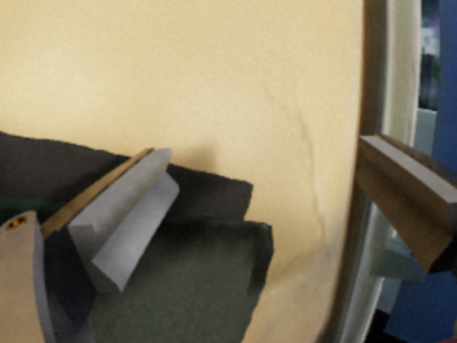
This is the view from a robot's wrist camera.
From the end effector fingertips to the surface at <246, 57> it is 8.4 cm.
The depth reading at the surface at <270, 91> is 18.5 cm.
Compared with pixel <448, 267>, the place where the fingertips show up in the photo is higher.
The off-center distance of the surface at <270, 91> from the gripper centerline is 0.6 cm right.
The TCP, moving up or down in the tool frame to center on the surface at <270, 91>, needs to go 2.3 cm up.
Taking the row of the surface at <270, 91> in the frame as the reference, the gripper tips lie below it.
